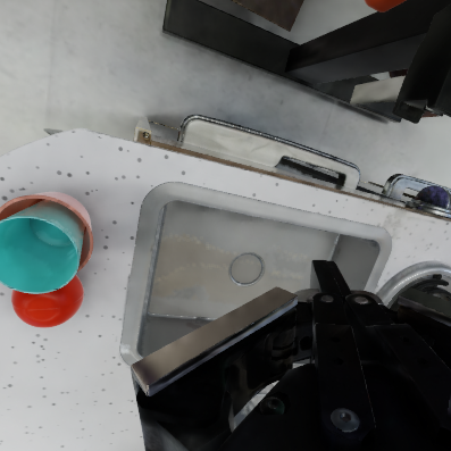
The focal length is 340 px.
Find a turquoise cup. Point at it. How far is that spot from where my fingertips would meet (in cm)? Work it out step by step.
Where the fingertips would meet: at (322, 276), depth ≈ 16.7 cm
Turquoise cup: at (55, 247), depth ≈ 25.4 cm
Forward = object depth − fingertip depth = 25.4 − 16.7 = 8.7 cm
Right of the fingertips ≈ -18.3 cm
Down from the fingertips ≈ -2.0 cm
Straight-line distance = √(forward² + right² + down²) = √(8.7² + (-18.3)² + (-2.0)²) = 20.4 cm
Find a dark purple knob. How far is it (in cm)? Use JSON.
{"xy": [444, 203], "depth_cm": 40.0}
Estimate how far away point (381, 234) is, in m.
0.345
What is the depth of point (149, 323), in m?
0.370
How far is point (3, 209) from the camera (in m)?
0.205
